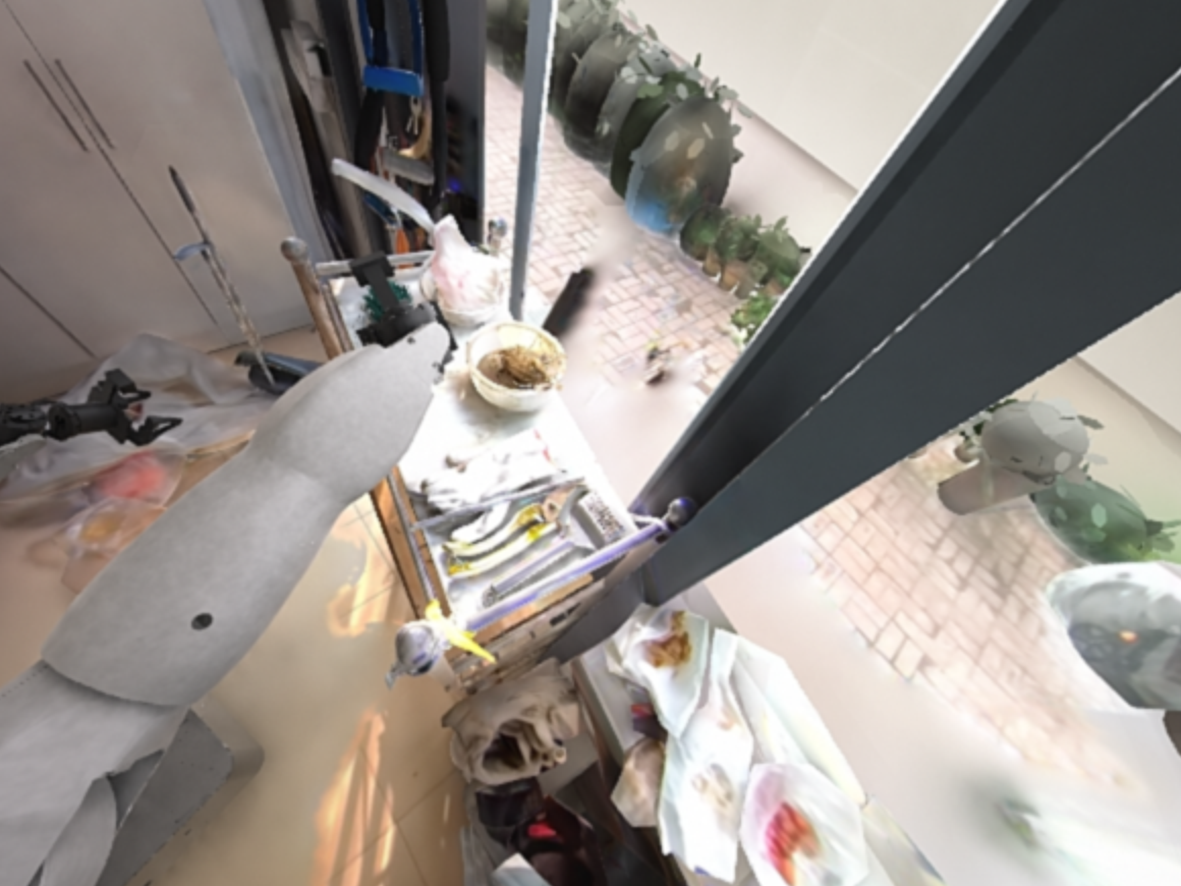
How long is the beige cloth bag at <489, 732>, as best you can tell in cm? About 23.6 centimeters.
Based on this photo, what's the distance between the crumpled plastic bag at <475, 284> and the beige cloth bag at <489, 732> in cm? About 75.9 centimeters.
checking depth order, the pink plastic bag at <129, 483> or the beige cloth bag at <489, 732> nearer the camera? The beige cloth bag.
